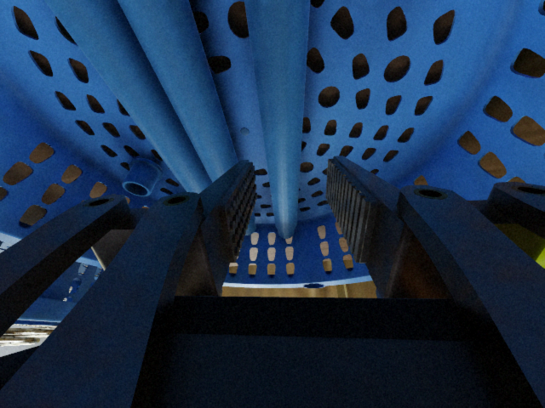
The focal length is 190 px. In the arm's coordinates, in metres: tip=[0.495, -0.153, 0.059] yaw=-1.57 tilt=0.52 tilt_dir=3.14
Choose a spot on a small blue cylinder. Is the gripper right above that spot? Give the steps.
Small blue cylinder: at (135, 181)
Where the gripper would land: (290, 164)
Offset right in the image ≈ -0.101 m
Offset up in the image ≈ -0.009 m
Image right, in the arm's axes = (cos(yaw), sin(yaw)) = (cos(-1.57), sin(-1.57)) = (0.001, -1.000)
Image up, in the arm's axes = (-sin(yaw), cos(yaw)) = (1.000, 0.001)
Move = offset right · image right + offset up · image up = -0.101 · (0.001, -1.000) + (-0.009) · (1.000, 0.001) = (-0.009, 0.101) m
Goal = tip + move = (0.495, -0.153) + (-0.009, 0.101) = (0.486, -0.052) m
Length of the move = √((-0.009)² + 0.101²) = 0.101 m
Lined up (within 0.02 m)? 0.101 ≥ 0.02, so no
